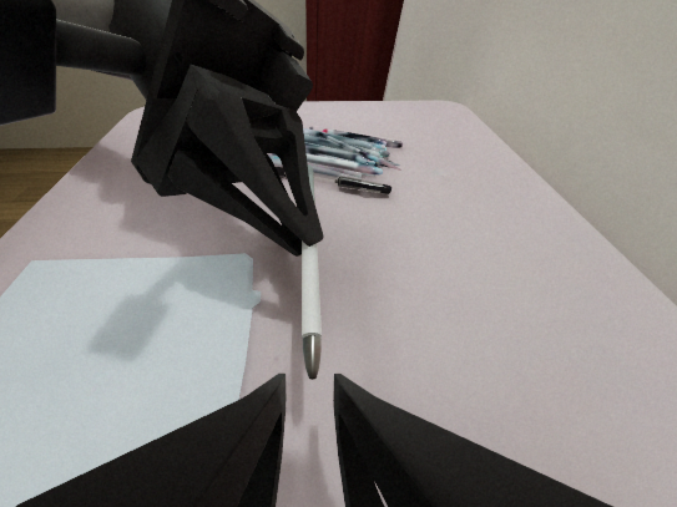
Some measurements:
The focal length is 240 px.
Q1. How far do you have to raise or lower the gripper, in its own frame, to point straight at the pen barrel at [309, 264] in cm? Number only. Positive means up.
A1. 4.5

Q2. Along the approach vector, what's the offset from the TCP to the pen barrel at [309, 264] in cm? Number only.
A2. 3.2

Q3. Do we move right or left to line up with the pen at [370, 171]?
A3. right

Q4. Teleop check — nudging the hand 36 cm forward, would it still be short of the pen at [370, 171]?
A4. No.

Q5. how far ahead along the gripper direction is the point at [616, 23]
[cm] Number only.
A5. 17.6

